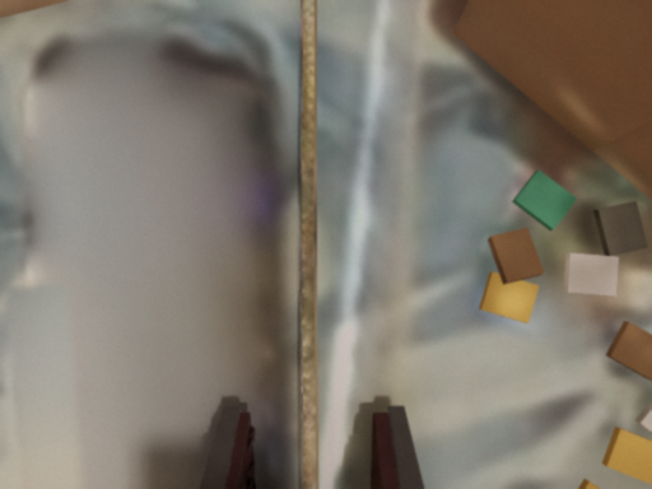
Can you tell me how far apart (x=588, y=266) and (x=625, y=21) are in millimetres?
59

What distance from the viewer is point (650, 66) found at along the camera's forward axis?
0.111 meters

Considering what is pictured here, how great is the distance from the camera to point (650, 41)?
0.348 ft

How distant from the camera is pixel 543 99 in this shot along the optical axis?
0.488 feet

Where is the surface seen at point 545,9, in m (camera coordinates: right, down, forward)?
(0.039, -0.042, 0.119)

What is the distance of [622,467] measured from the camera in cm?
14.5

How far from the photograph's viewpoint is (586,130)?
0.146m

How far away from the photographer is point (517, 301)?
0.147 m

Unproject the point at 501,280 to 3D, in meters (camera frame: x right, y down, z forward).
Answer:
(0.039, 0.008, 0.147)

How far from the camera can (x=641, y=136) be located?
0.432ft

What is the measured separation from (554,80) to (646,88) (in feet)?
0.077

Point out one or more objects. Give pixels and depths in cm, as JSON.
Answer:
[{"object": "loose chip", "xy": [624, 219], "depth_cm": 14.8}, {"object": "thin skewer", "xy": [308, 159], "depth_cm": 14.7}]

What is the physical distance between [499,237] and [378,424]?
4.9 cm

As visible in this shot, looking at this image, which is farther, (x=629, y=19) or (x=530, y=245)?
(x=530, y=245)

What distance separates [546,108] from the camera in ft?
0.495

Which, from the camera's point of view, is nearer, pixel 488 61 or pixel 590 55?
pixel 590 55

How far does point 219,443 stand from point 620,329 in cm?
9.1

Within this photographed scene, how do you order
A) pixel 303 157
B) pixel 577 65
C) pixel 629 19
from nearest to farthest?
pixel 629 19, pixel 577 65, pixel 303 157
